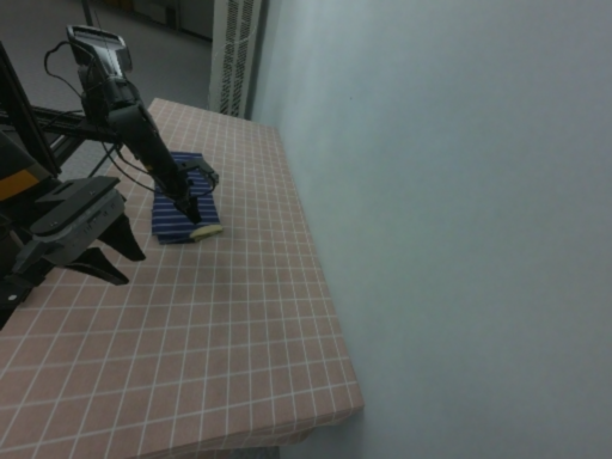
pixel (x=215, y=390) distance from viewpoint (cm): 39
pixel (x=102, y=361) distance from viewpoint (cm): 37
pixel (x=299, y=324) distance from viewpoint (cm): 52
